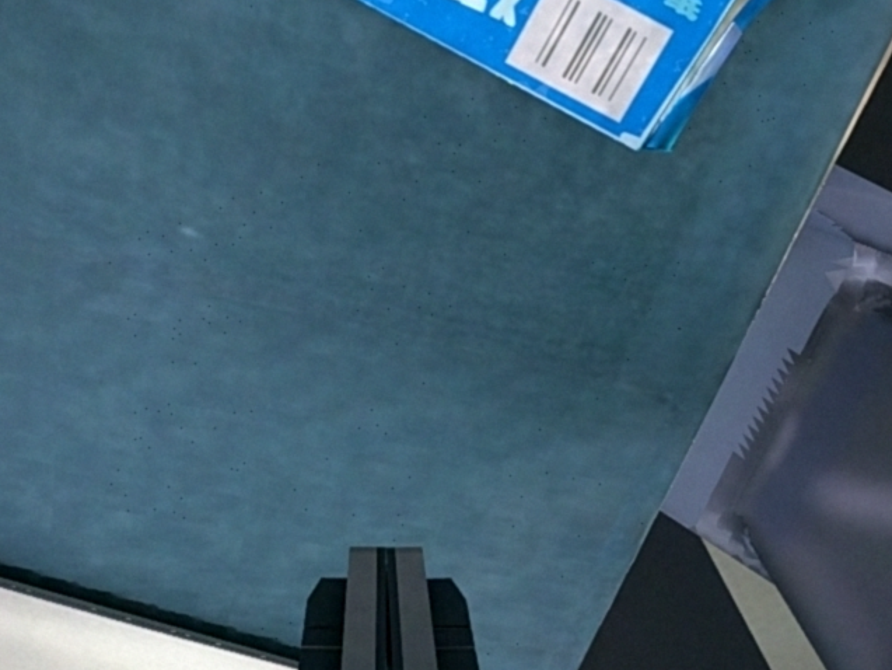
I need to move sideways to line up with the point at x=850, y=562, and the move is twenty-seven centimetres to the right.
Looking down the gripper's axis, the fingertips are behind the point at x=850, y=562 by twenty-two centimetres.
In the eye-in-hand camera, the up/down gap between the gripper's aim and the point at x=332, y=139 is six centimetres up.
Relative to the end effector, the point at x=332, y=139 falls on the left.
The remaining forward travel before the fingers are even with the point at x=332, y=139 is sixteen centimetres.
